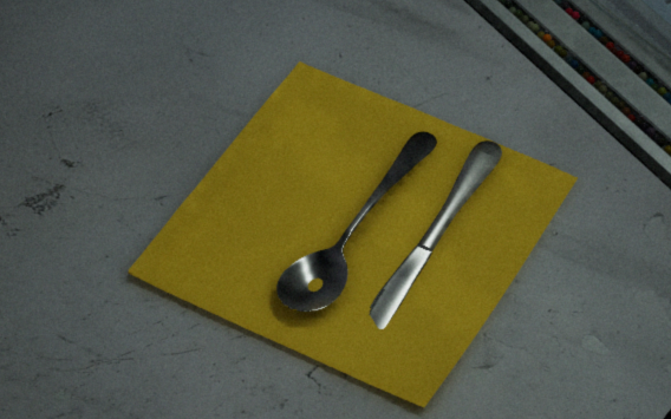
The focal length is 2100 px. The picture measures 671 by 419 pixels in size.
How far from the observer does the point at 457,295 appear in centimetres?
122.4

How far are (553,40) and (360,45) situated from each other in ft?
0.415

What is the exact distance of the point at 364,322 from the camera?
1.209 m

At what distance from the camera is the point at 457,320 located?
1.213 metres

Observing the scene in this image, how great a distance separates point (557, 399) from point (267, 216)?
0.210 m

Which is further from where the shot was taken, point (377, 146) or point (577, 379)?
point (377, 146)

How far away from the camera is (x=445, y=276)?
4.047 feet

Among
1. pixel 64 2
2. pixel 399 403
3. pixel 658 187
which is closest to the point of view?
pixel 399 403

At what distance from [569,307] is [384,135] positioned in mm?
170

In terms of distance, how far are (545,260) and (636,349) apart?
0.266 feet

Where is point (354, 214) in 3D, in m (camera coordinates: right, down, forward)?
(0.012, 0.003, 1.263)

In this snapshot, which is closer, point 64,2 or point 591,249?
point 591,249

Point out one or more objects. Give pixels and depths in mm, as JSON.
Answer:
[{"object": "silver utensil", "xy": [308, 269], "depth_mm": 1232}, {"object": "yellow square sheet", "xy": [292, 182], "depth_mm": 1278}]

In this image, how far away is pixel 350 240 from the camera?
4.099 ft

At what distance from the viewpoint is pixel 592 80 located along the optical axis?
1.349 meters

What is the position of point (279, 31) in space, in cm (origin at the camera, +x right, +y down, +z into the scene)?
(-3.7, -11.6, 136.5)

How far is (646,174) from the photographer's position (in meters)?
1.292

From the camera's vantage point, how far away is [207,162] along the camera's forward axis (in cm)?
129.0
